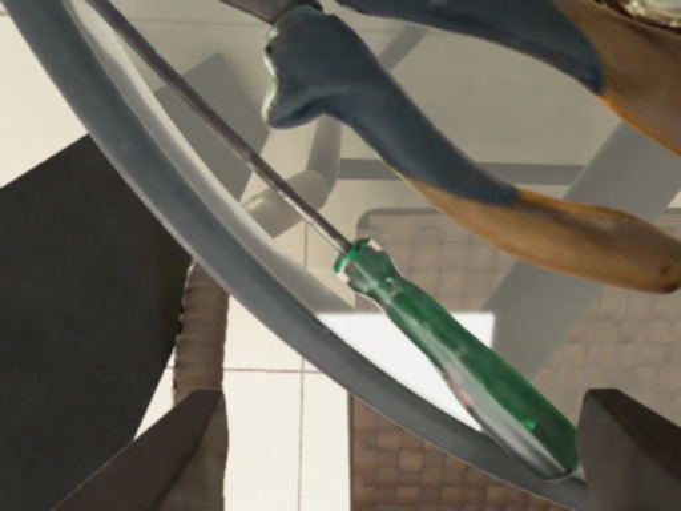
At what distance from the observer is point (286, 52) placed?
0.131 meters

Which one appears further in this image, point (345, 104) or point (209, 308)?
point (209, 308)

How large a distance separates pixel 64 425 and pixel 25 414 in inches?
0.84

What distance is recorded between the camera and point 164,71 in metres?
0.149

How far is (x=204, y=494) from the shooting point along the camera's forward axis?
0.238ft

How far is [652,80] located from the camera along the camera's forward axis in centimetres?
13.8

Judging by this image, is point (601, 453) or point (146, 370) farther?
point (146, 370)

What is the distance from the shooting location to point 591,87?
0.143 m

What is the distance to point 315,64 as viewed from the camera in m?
0.131

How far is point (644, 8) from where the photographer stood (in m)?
0.131

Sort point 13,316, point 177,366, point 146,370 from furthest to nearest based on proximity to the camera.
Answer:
point 177,366, point 146,370, point 13,316

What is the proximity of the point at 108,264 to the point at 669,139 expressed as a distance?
12.71 inches

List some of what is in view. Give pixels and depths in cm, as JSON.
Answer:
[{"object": "green screwdriver", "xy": [374, 278], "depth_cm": 16.3}]

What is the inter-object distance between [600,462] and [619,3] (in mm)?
102

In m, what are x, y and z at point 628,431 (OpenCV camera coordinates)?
(0.034, 0.021, 0.072)

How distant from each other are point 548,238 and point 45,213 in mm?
292

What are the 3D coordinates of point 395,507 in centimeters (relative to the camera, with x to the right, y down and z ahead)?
(6.5, 29.6, 71.0)

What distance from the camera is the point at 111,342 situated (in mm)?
342
